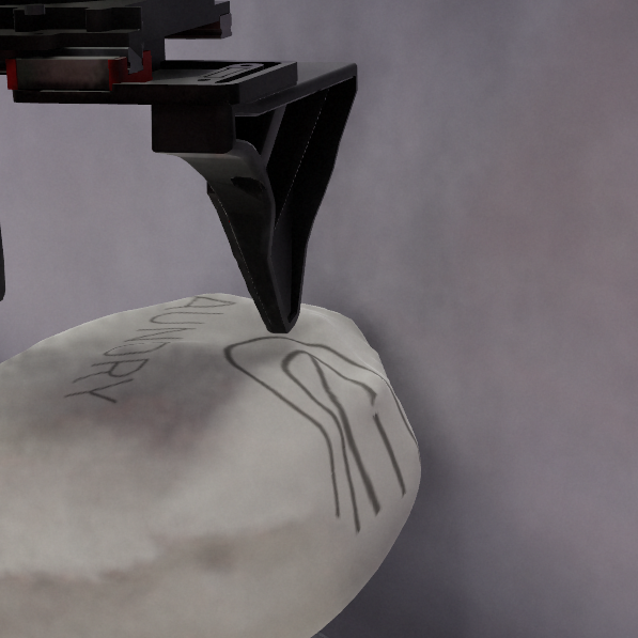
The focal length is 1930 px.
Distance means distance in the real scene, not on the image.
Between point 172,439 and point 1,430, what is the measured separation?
53 millimetres

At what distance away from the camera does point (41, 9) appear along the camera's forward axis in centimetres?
47.8

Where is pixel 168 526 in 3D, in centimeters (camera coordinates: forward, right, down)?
(52.6, -4.1, 5.7)

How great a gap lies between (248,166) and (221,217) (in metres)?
0.04

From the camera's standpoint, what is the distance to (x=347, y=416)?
562 mm

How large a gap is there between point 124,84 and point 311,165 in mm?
104

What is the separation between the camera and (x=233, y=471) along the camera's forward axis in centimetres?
53.6

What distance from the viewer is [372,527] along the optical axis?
1.878 ft

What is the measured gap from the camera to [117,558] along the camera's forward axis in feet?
1.73

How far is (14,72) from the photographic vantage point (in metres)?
0.48

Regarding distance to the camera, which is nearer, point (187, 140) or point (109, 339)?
point (187, 140)

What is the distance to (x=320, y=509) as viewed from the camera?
1.796 ft

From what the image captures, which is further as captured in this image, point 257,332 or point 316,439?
point 257,332

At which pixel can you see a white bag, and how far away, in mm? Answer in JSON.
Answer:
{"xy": [191, 508], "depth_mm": 529}

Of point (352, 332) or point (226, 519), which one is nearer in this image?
point (226, 519)

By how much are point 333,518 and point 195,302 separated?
0.341 ft

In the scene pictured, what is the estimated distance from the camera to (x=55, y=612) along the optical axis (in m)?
0.54

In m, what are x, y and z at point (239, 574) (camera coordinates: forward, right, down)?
(0.541, -0.022, 0.072)
